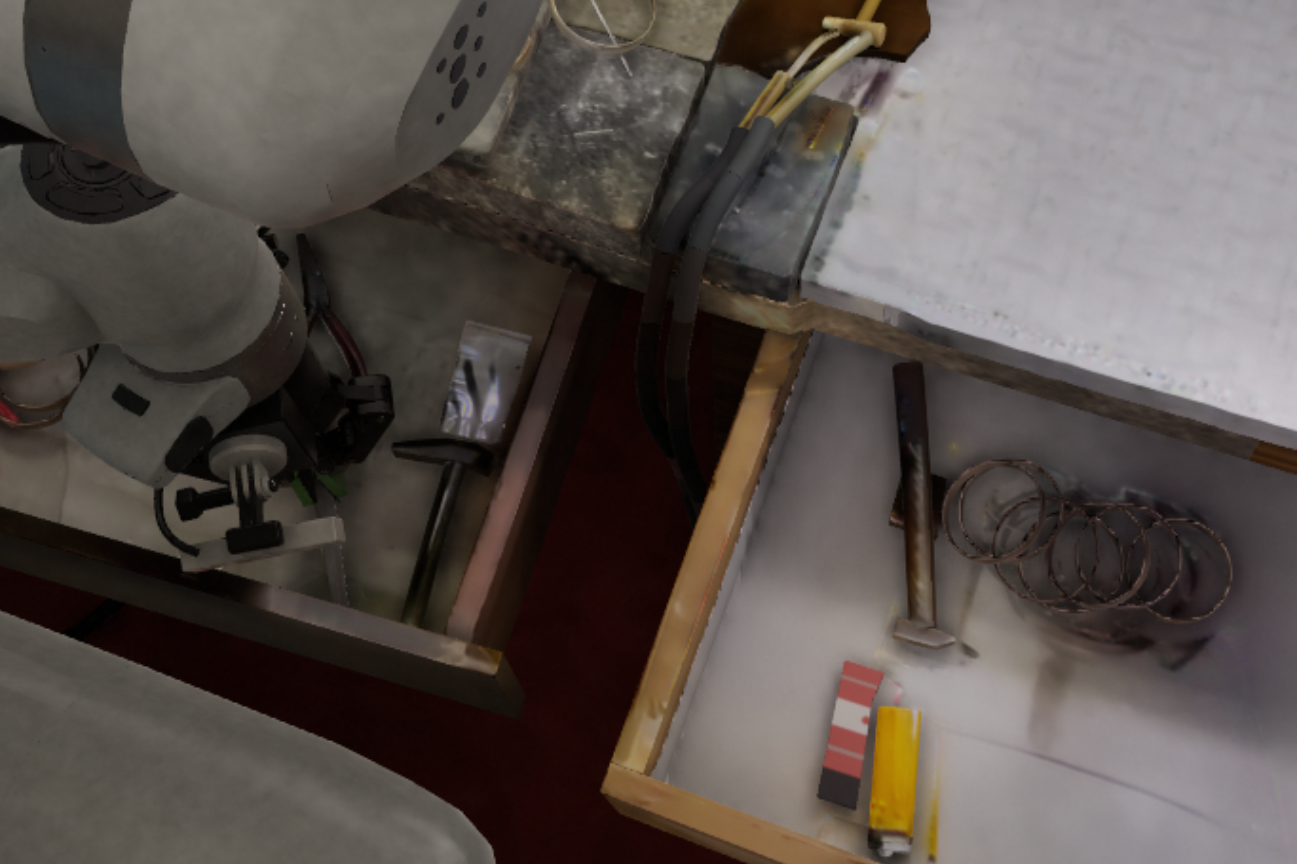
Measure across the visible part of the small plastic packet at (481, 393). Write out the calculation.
True size ≈ 7.5 cm
Endpoints: (470, 438), (498, 328)
Apparent size = √((498 − 470)² + (438 − 328)²) = 114 px
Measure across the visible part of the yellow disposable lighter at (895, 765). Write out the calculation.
True size ≈ 8.1 cm
Endpoints: (889, 856), (899, 708)
Apparent size = √((899 − 889)² + (856 − 708)²) = 148 px
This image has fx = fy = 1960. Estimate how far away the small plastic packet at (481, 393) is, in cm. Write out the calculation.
Depth = focal length × true size / apparent size = 1960 × 7.5 / 114 = 128.9 cm
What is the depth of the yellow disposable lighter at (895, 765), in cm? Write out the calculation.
Depth = focal length × true size / apparent size = 1960 × 8.1 / 148 = 107.3 cm
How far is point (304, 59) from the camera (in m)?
0.369
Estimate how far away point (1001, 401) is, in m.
1.178
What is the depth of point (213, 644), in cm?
190.5
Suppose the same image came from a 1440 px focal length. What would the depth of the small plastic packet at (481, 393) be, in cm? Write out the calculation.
Depth = focal length × true size / apparent size = 1440 × 7.5 / 114 = 94.7 cm
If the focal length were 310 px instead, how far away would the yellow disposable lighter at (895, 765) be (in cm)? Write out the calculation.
Depth = focal length × true size / apparent size = 310 × 8.1 / 148 = 17.0 cm
